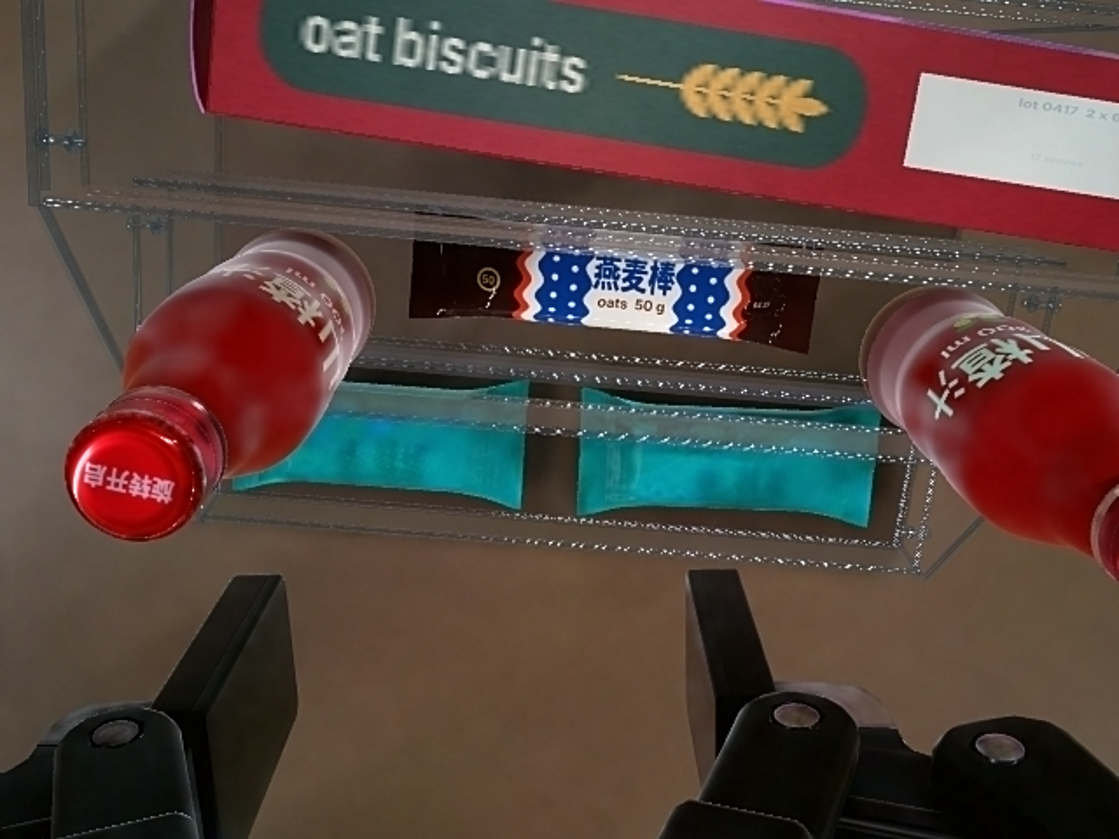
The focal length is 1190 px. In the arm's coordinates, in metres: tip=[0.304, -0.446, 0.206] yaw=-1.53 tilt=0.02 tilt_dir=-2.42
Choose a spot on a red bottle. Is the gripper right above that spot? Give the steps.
Red bottle: pixel (289, 285)
Spot straight below the gripper: (522, 297)
Error right in the image ~ -0.061 m
Error up in the image ~ 0.020 m
Image right, in the arm's axes = (cos(yaw), sin(yaw)) = (cos(-1.53), sin(-1.53)) = (0.041, -0.999)
Image up, in the arm's axes = (-sin(yaw), cos(yaw)) = (0.999, 0.041)
Move = error right * image right + error up * image up = -0.061 * (0.041, -0.999) + 0.020 * (0.999, 0.041) = (0.017, 0.062) m
New position = tip + move = (0.304, -0.446) + (0.017, 0.062) = (0.321, -0.384) m
Length of the move = sqrt(0.017**2 + 0.062**2) = 0.064 m
Lined up (within 0.02 m)? 0.064 >= 0.02, so no
